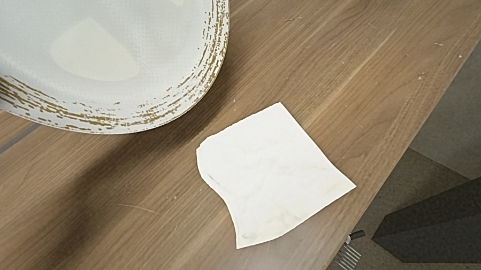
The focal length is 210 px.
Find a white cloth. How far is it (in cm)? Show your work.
Location: (289, 186)
Endpoints: (245, 118), (299, 223)
Apparent size = sqrt((299 - 245)^2 + (223 - 118)^2) = 118 px
True size: about 15.0 cm
Depth = focal length * true size / apparent size = 210 * 15.0 / 118 = 26.7 cm
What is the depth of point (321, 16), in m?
0.405
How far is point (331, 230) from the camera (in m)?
0.224
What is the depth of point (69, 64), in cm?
18.2
